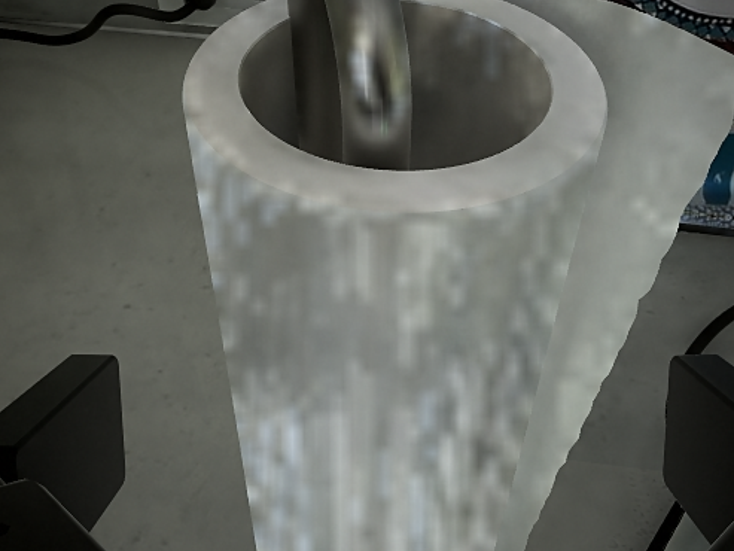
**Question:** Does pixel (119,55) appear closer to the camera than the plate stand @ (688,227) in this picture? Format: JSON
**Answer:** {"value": false}

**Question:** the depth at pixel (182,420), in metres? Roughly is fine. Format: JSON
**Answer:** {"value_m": 0.43}

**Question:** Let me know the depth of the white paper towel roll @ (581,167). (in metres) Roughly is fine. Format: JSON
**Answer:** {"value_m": 0.10}

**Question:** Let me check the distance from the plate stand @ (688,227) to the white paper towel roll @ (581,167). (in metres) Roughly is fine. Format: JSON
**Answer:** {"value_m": 0.41}

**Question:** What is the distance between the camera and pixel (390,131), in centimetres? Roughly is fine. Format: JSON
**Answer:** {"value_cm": 10}

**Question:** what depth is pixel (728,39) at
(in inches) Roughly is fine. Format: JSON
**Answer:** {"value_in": 19}

